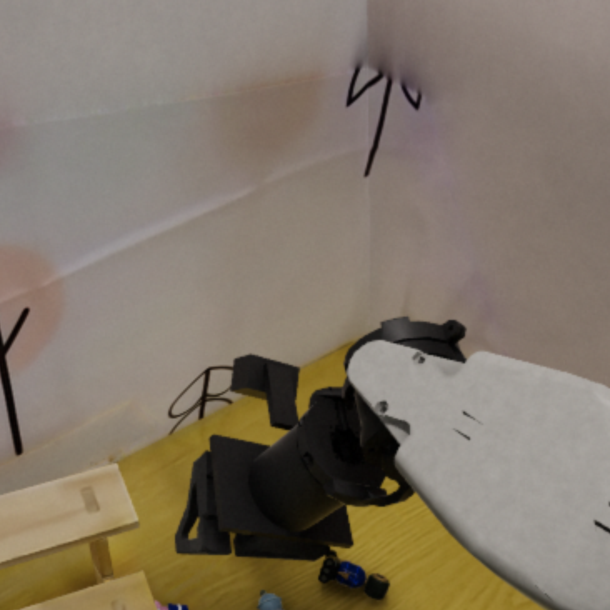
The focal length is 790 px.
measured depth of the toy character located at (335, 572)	0.68 m
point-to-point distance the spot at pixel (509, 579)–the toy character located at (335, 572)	0.38 m
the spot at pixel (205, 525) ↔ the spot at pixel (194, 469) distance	0.04 m
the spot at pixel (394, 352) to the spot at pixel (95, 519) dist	0.27 m
